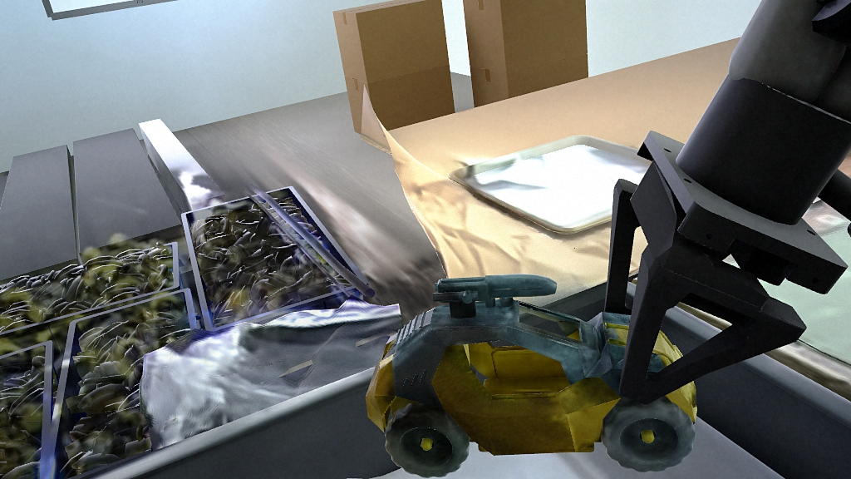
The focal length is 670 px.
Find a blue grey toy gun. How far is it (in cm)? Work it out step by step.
Pixel: (510, 287)
Opposite edges: (433, 300), (555, 290)
Span in pixels = sqrt((555 - 433)**2 + (300 - 290)**2) = 122 px
True span ~ 6.0 cm
Depth = focal length * true span / span in pixels = 670 * 6.0 / 122 = 33.0 cm
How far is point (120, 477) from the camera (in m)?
0.45
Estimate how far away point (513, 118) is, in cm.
146.6
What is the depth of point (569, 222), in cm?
92.2
